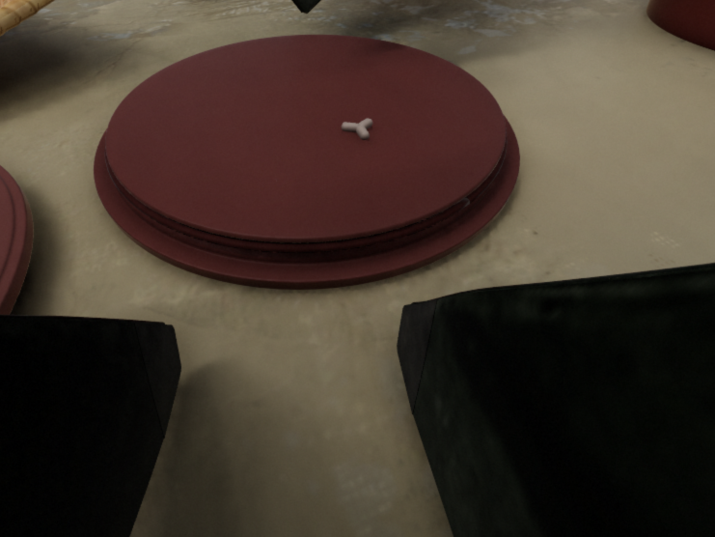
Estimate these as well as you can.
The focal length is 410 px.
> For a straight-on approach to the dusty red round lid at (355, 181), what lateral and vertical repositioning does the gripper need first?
right 0.6 in and up 0.3 in
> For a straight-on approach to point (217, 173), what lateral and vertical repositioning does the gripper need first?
left 0.8 in and up 0.3 in
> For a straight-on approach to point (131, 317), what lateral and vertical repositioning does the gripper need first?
left 1.5 in and down 0.6 in
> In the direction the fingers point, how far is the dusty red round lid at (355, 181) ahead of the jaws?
1.6 in
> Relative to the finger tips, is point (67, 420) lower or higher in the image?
lower
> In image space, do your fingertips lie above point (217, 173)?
no
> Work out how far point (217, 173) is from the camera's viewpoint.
4.5 in
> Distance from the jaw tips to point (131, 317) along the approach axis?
0.5 in
